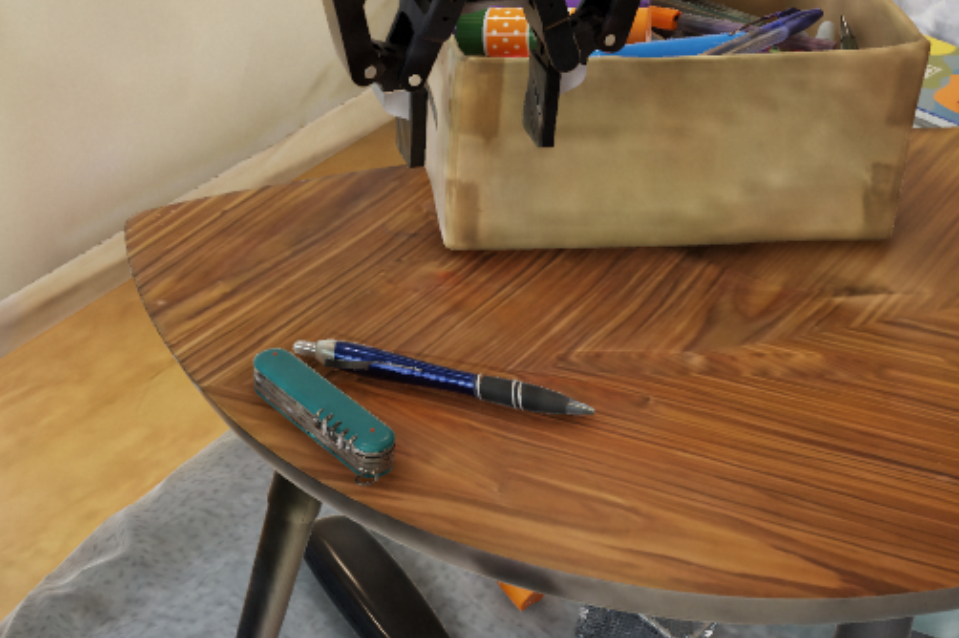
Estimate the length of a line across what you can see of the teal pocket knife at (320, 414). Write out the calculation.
Physical span ≈ 2.4 cm
Edge pixels: (305, 432), (342, 391)
Span in pixels = √((342 - 305)² + (432 - 391)²) = 55 px
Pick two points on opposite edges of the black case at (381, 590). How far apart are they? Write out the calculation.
Physical span ≈ 6.3 cm
Edge pixels: (343, 619), (405, 573)
Span in pixels = √((405 - 343)² + (619 - 573)²) = 77 px
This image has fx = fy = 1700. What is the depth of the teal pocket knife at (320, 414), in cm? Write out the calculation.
Distance = focal length × physical span / span in pixels = 1700 × 2.4 / 55 = 74.2 cm
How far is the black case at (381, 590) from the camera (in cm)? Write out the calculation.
Distance = focal length × physical span / span in pixels = 1700 × 6.3 / 77 = 139.1 cm
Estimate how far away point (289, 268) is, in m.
0.86
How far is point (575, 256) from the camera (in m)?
0.87
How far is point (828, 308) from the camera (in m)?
0.82
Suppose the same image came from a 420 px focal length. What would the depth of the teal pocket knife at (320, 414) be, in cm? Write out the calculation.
Distance = focal length × physical span / span in pixels = 420 × 2.4 / 55 = 18.3 cm
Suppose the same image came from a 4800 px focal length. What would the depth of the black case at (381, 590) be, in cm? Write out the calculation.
Distance = focal length × physical span / span in pixels = 4800 × 6.3 / 77 = 392.7 cm
